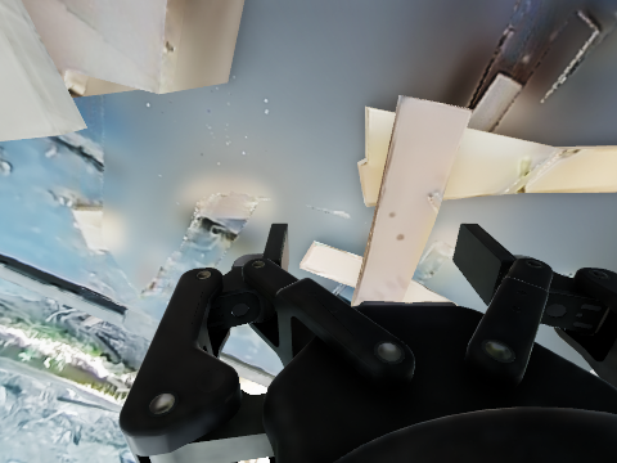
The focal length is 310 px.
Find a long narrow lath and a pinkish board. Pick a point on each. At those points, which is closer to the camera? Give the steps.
Long narrow lath: at (342, 268), depth ≈ 38.5 cm
Pinkish board: at (406, 214), depth ≈ 34.0 cm
Comparison: 34.0 < 38.5
Answer: pinkish board
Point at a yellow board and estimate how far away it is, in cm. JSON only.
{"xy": [537, 166], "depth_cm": 33.0}
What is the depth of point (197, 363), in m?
0.075
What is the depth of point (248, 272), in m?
0.110
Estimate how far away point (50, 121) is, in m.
0.143
